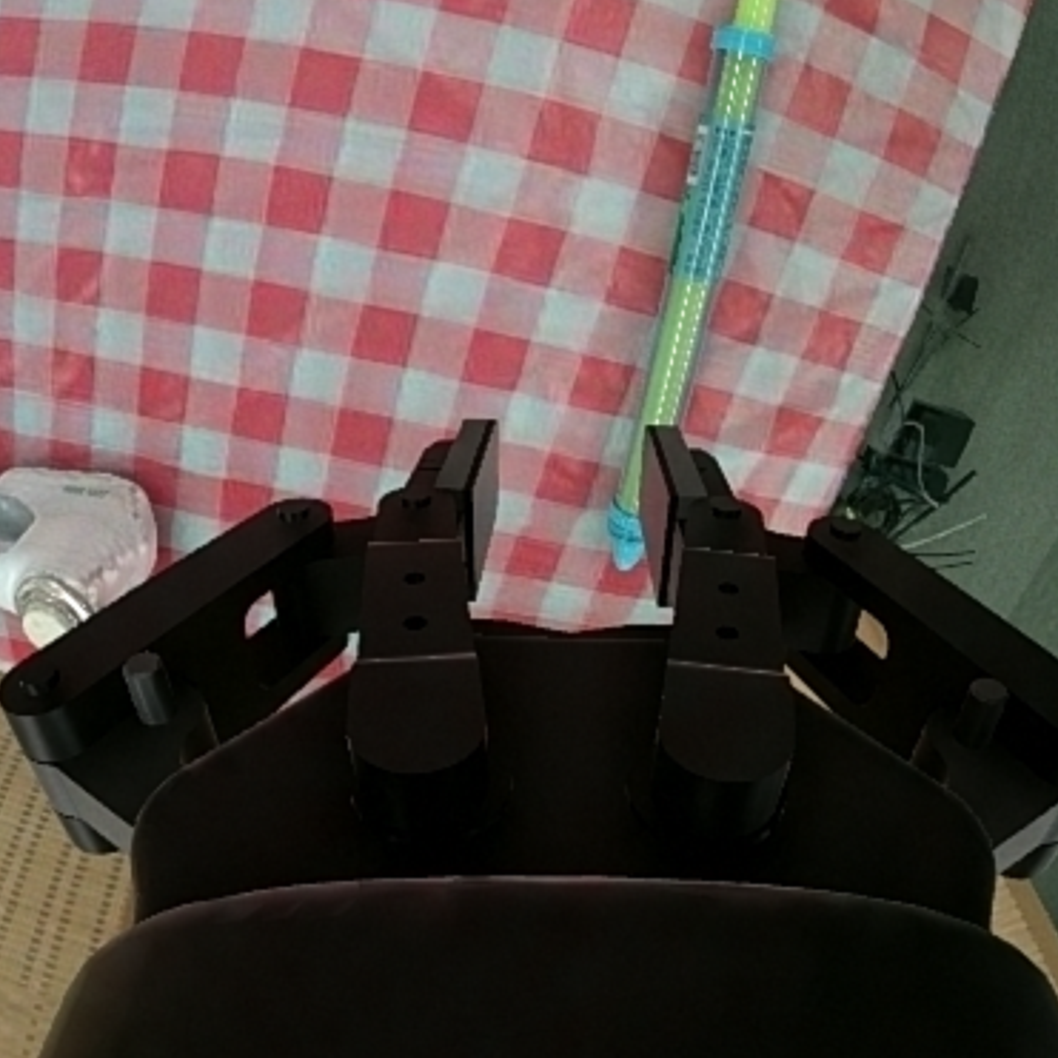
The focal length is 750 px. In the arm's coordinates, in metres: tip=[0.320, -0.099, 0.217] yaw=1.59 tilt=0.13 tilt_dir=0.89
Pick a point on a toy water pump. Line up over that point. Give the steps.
Toy water pump: pixel (691, 289)
Spot straight below the gripper: (524, 239)
Gap right in the picture ~ 0.080 m
Gap up in the picture ~ -0.017 m
Picture right, in the arm's axes = (cos(yaw), sin(yaw)) = (cos(1.59), sin(1.59)) = (-0.019, 1.000)
Picture up, in the arm's axes = (-sin(yaw), cos(yaw)) = (-1.000, -0.019)
Move = gap right * picture right + gap up * picture up = 0.080 * (-0.019, 1.000) + (-0.017) * (-1.000, -0.019) = (0.015, 0.080) m
Target = tip + move = (0.320, -0.099) + (0.015, 0.080) = (0.335, -0.019) m
Distance to move = sqrt(0.015**2 + 0.080**2) = 0.081 m
Lined up already (within 0.02 m)? 0.081 >= 0.02, so no
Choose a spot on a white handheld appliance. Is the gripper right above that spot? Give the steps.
White handheld appliance: pixel (41, 529)
Spot straight below the gripper: (524, 239)
Gap right in the picture ~ -0.280 m
Gap up in the picture ~ -0.135 m
Picture right, in the arm's axes = (cos(yaw), sin(yaw)) = (cos(1.59), sin(1.59)) = (-0.019, 1.000)
Picture up, in the arm's axes = (-sin(yaw), cos(yaw)) = (-1.000, -0.019)
Move = gap right * picture right + gap up * picture up = -0.280 * (-0.019, 1.000) + (-0.135) * (-1.000, -0.019) = (0.140, -0.277) m
Target = tip + move = (0.320, -0.099) + (0.140, -0.277) = (0.460, -0.376) m
Distance to move = sqrt(0.140**2 + (-0.277)**2) = 0.310 m
Lined up (within 0.02 m)? 0.310 >= 0.02, so no
